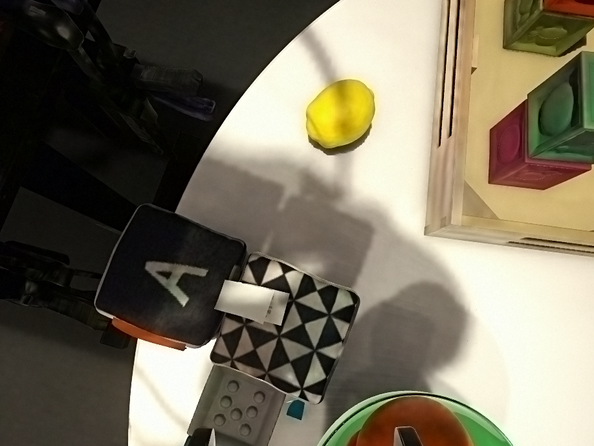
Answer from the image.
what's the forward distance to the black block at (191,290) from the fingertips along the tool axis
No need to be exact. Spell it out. four inches
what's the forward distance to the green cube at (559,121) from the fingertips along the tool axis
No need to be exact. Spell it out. five inches
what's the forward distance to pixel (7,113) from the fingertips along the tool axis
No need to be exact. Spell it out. seven inches
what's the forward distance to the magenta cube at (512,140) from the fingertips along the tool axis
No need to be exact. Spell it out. seven inches
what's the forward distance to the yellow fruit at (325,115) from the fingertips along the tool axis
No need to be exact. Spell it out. seven inches
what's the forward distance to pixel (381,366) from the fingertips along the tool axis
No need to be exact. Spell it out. six inches
